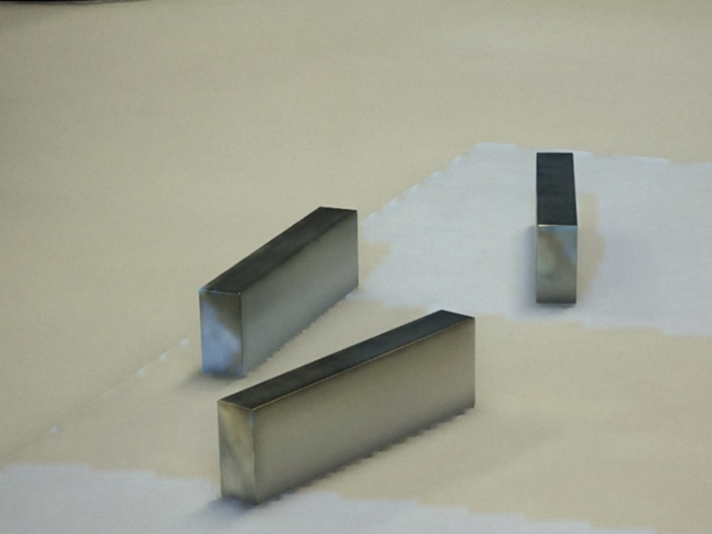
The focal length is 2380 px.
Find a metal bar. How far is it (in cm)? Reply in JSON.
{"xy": [259, 426], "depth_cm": 38.1}
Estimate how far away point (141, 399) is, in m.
0.432
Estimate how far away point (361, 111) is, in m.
0.665
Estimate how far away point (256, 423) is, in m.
0.381
